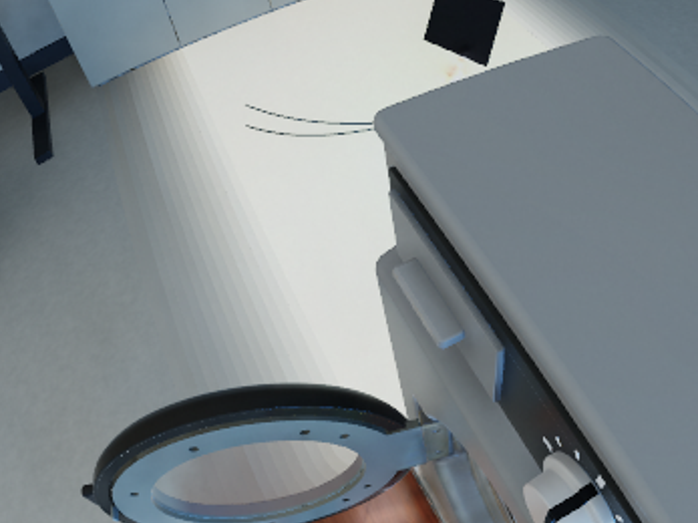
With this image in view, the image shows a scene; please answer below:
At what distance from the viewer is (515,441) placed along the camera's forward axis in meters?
0.30

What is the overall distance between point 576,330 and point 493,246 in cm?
4.8

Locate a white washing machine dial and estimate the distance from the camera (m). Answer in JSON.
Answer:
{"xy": [572, 491], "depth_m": 0.222}

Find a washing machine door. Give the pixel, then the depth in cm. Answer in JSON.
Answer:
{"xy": [147, 469], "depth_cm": 41.7}

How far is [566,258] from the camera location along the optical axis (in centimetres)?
24.2

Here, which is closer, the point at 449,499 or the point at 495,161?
the point at 495,161

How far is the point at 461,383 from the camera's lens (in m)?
0.32

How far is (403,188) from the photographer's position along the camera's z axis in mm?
303

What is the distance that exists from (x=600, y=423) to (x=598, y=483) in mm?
30

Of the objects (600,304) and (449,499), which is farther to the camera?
(449,499)

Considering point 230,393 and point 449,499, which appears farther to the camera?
point 449,499

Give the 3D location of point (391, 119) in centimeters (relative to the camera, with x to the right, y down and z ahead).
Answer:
(1.9, -6.6, 30.2)

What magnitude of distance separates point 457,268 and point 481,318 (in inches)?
0.96

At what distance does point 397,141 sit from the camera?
0.961 feet

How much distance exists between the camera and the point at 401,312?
36.0 centimetres

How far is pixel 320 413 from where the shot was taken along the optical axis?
40.6cm

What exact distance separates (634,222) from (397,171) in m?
0.11

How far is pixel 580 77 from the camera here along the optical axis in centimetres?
30.4

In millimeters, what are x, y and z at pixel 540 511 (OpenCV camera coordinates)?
(74, 97, 235)

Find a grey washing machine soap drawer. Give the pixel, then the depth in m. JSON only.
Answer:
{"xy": [421, 272], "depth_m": 0.310}
